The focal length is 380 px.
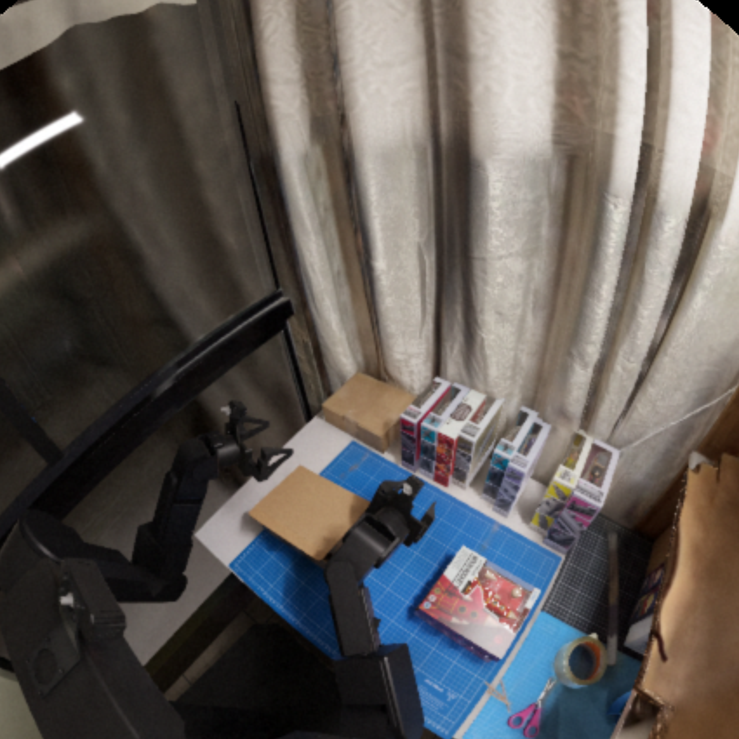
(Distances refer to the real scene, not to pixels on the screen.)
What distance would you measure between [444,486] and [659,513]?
0.523 metres

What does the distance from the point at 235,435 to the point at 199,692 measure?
38.27 inches

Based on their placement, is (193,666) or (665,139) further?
(193,666)

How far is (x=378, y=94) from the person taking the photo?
539 millimetres

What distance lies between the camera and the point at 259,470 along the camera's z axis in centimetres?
66.6

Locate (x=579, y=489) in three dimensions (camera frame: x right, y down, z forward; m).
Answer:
(0.382, 0.200, 0.597)

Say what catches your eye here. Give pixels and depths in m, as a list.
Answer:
- clear tape roll (593, 642): 0.513 m
- red orange figure box (458, 421): 0.784 m
- magenta figure box (562, 531): 0.660 m

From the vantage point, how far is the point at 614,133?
36.0 centimetres

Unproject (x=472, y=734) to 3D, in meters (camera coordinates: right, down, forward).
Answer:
(0.192, 0.621, 0.432)

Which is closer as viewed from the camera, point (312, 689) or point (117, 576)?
point (117, 576)

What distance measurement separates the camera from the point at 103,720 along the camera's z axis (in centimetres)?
16.8

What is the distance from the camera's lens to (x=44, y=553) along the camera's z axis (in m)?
0.314

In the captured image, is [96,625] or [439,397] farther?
[439,397]

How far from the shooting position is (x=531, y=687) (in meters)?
0.485

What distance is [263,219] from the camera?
913mm

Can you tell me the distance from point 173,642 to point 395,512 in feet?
3.778

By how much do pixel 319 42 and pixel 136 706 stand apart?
104.7 cm

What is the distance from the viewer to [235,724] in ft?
1.982
